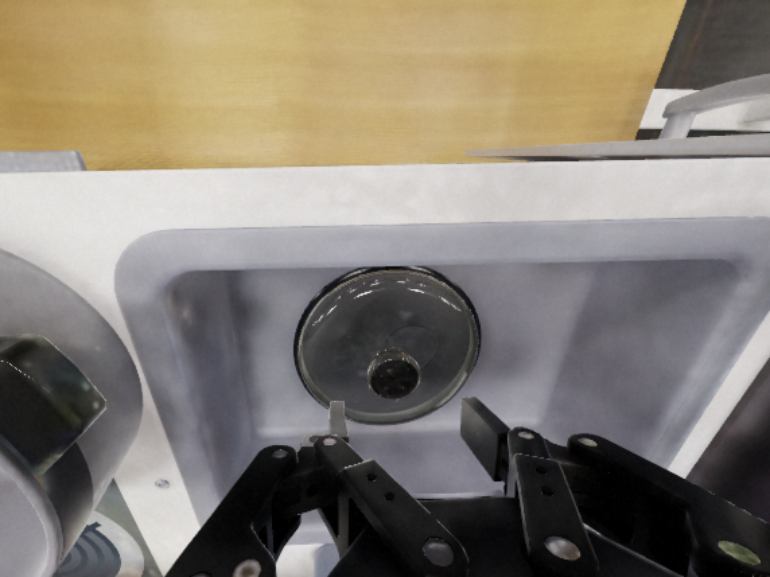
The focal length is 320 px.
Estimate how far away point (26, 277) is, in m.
0.103
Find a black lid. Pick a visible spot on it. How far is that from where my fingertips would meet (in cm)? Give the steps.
Where the fingertips would meet: at (402, 417), depth ≈ 16.8 cm
Black lid: at (377, 326), depth ≈ 18.9 cm
Ahead = object depth - fingertip depth = 18.9 - 16.8 = 2.1 cm
Right of the fingertips ≈ -1.0 cm
Down from the fingertips ≈ -4.6 cm
Straight-line distance = √(ahead² + right² + down²) = √(2.1² + (-1.0)² + (-4.6)²) = 5.2 cm
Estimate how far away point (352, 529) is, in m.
0.093
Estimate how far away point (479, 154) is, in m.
0.447
